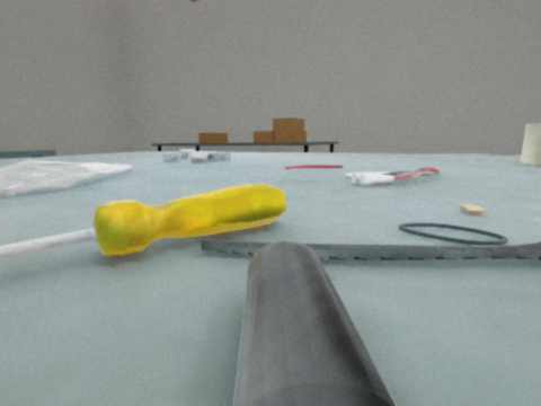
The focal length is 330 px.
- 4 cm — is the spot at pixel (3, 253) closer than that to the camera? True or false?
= false
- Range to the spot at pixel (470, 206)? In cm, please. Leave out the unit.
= 17.2
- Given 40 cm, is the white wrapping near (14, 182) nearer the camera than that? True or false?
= true
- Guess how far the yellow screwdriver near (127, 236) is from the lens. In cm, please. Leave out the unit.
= 9.4
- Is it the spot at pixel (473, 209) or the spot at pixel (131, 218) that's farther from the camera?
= spot at pixel (473, 209)
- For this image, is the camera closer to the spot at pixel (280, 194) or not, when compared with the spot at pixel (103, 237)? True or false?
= false
